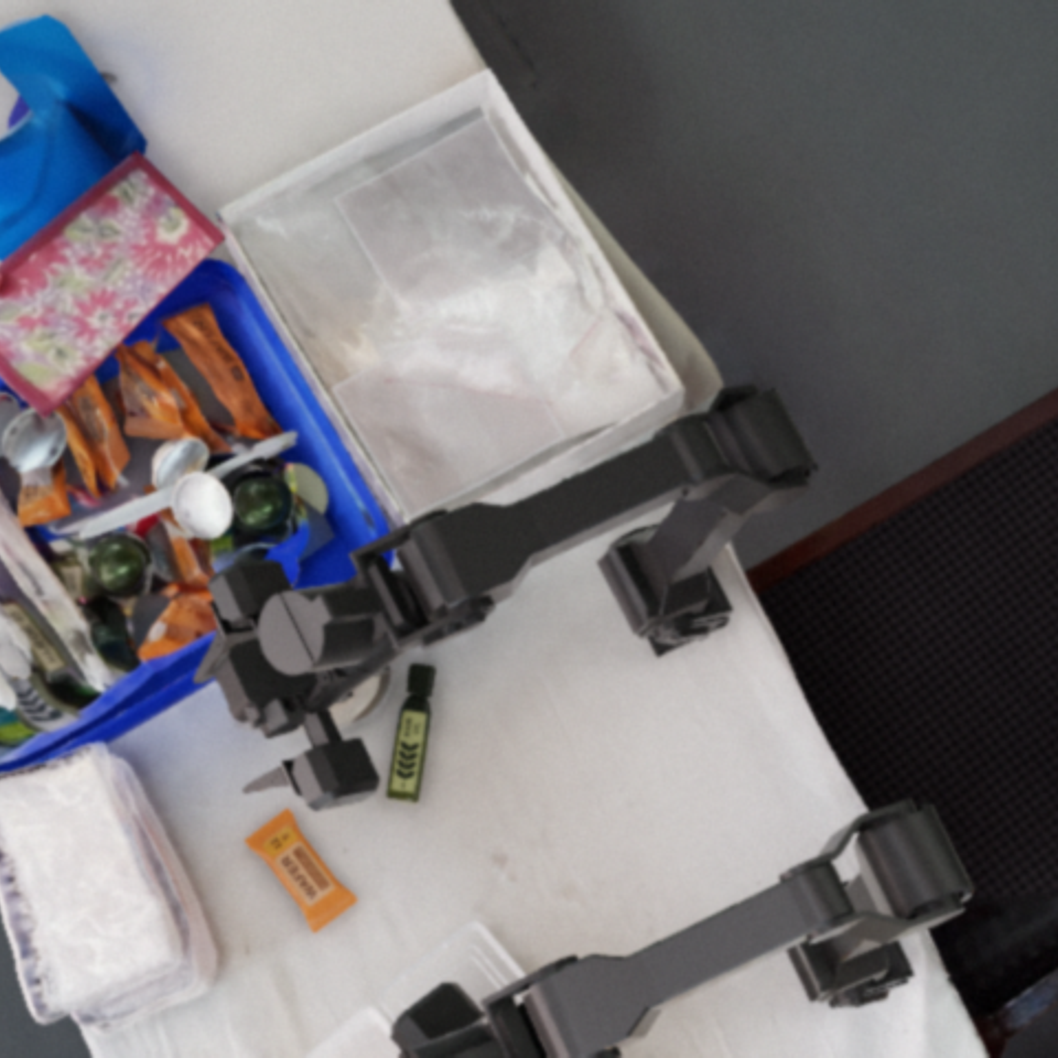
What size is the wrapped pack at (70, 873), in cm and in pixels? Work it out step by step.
Actual span ≈ 18.7 cm
Opposite edges: (34, 765), (112, 998)
Span in the image = √((112 - 34)² + (998 - 765)²) = 246 px
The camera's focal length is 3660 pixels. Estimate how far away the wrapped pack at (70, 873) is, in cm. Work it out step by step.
Depth = focal length · actual span / span in the image = 3660 · 18.7 / 246 = 278.2 cm
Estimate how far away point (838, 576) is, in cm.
323.2
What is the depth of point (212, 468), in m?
2.992
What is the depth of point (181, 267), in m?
2.959
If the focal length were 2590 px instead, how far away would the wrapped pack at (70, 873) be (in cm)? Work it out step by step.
Depth = focal length · actual span / span in the image = 2590 · 18.7 / 246 = 196.9 cm
